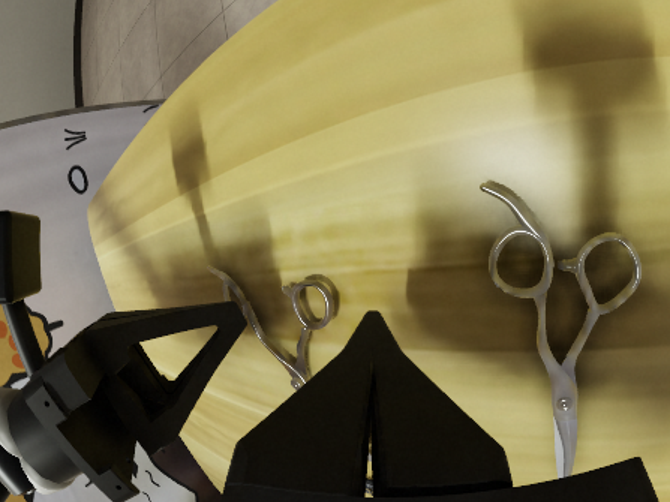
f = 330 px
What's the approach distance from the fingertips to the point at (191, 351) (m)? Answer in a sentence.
Projected onto the approach axis, the distance from the fingertips to the point at (191, 351) comes to 0.107 meters.

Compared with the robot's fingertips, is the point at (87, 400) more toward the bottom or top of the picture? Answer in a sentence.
The point at (87, 400) is nearer the bottom of the picture than the robot's fingertips.

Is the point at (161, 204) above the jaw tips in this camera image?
Yes.

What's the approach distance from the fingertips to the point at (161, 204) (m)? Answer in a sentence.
Projected onto the approach axis, the distance from the fingertips to the point at (161, 204) comes to 0.127 meters.

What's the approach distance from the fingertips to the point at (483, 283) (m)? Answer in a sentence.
Projected onto the approach axis, the distance from the fingertips to the point at (483, 283) comes to 0.013 meters.

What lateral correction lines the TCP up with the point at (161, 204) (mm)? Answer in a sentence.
Centering the tool tip on the point at (161, 204) calls for a sideways translation of 172 millimeters to the left.

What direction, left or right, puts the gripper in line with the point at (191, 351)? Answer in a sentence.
To reach the point at (191, 351), the hand has to go left.

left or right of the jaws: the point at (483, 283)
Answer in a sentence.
In this image, the point at (483, 283) sits on the gripper's right.

